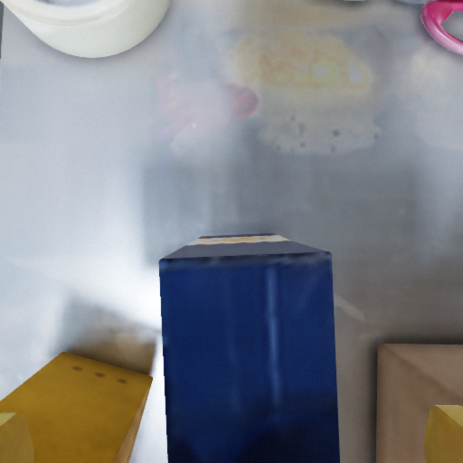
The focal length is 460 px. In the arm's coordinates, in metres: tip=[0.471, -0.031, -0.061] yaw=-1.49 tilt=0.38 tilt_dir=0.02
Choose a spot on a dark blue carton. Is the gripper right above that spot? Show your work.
Dark blue carton: pixel (263, 341)
Spot straight below the gripper: (224, 390)
Error right in the picture ≈ 0.011 m
Error up in the picture ≈ 0.012 m
Picture right, in the arm's axes = (cos(yaw), sin(yaw)) = (cos(-1.49), sin(-1.49)) = (0.081, -0.997)
Picture up, in the arm's axes = (-sin(yaw), cos(yaw)) = (0.997, 0.081)
Move = error right × picture right + error up × picture up = 0.011 × (0.081, -0.997) + 0.012 × (0.997, 0.081) = (0.013, -0.010) m
Goal = tip + move = (0.471, -0.031) + (0.013, -0.010) = (0.484, -0.041) m
Length of the move = √(0.013² + (-0.010)²) = 0.016 m
Lined up (within 0.02 m)? 0.016 < 0.02, so yes
